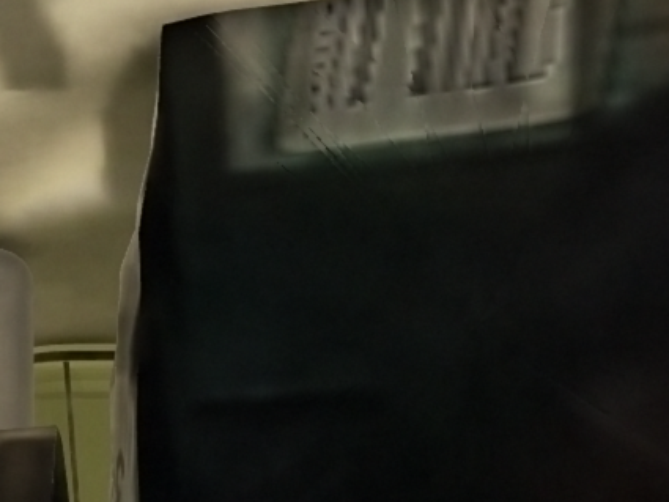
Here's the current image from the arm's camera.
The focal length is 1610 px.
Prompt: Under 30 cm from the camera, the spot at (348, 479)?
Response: Yep

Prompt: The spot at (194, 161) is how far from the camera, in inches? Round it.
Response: About 7 in

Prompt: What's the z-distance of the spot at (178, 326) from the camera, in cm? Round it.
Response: About 16 cm

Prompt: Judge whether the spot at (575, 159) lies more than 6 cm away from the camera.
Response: Yep

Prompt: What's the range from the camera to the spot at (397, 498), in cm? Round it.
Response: About 15 cm

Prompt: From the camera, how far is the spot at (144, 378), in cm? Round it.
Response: About 16 cm

